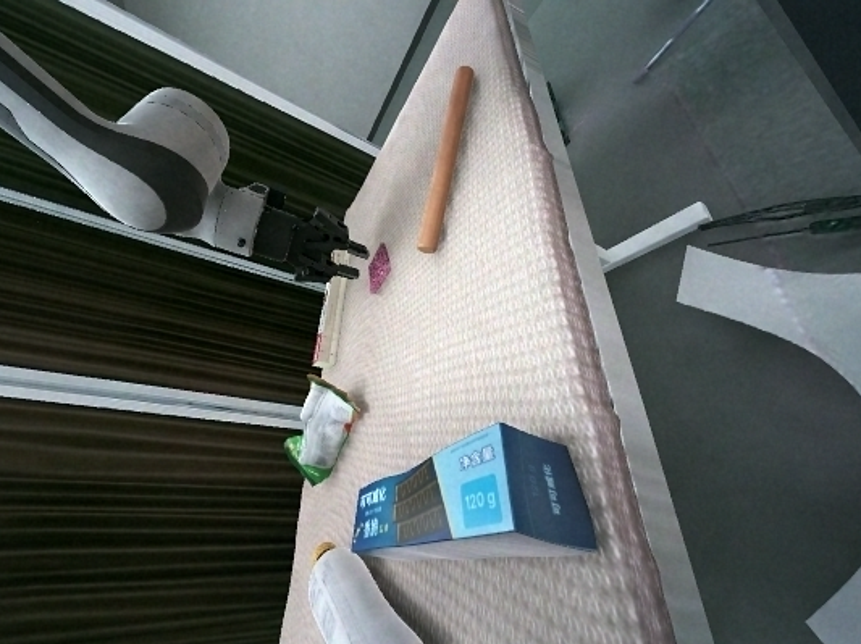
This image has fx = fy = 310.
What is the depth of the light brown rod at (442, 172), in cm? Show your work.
Actual size: about 24.2 cm
Opposite edges: (425, 253), (467, 66)
Size in pixels = sqrt((467 - 425)^2 + (253 - 66)^2) = 192 px
Depth = focal length * actual size / size in pixels = 310 * 24.2 / 192 = 39.1 cm
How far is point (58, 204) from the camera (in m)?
0.861
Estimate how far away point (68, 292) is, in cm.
71.3
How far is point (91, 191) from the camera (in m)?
0.283
